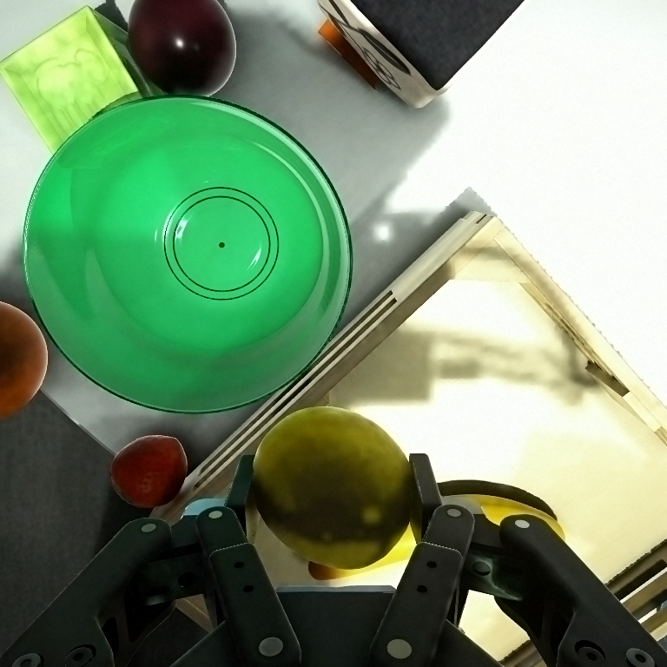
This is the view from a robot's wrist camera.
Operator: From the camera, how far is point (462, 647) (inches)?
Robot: 5 inches.
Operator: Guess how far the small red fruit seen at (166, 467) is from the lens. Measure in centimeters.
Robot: That's 34 centimeters.
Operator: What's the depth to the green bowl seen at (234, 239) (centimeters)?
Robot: Approximately 34 centimeters.
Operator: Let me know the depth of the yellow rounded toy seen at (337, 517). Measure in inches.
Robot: Looks like 7 inches.
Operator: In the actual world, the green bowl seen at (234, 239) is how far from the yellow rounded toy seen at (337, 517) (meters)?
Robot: It's about 0.21 meters.
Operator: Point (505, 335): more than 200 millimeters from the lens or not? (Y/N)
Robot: Y
